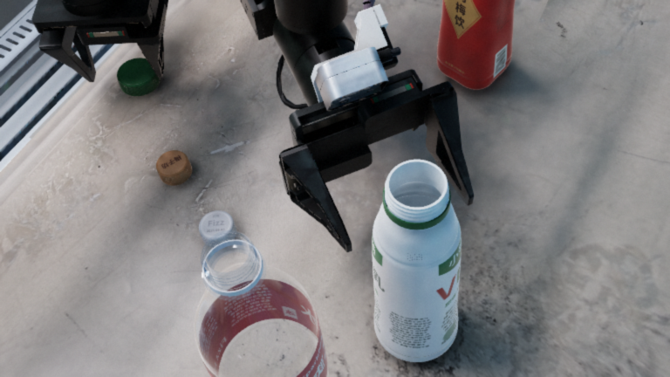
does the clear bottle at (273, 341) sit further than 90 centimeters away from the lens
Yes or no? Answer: no
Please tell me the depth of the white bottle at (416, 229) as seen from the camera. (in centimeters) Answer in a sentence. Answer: The camera depth at the white bottle at (416, 229) is 45.6 centimeters.
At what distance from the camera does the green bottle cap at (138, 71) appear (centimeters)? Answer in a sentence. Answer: Measured from the camera, the green bottle cap at (138, 71) is 77.6 centimeters away.
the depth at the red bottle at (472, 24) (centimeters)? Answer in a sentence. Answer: The z-distance from the camera to the red bottle at (472, 24) is 68.0 centimeters.
